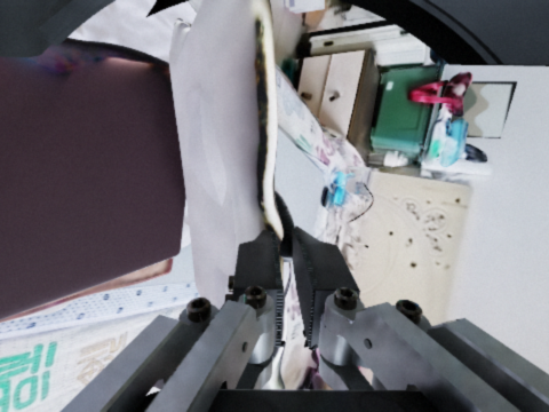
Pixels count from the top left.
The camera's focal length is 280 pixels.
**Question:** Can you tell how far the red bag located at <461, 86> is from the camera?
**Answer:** about 140.6cm

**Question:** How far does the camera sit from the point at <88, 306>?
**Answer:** about 37.0cm

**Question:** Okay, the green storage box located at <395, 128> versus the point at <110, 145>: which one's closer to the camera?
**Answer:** the point at <110, 145>

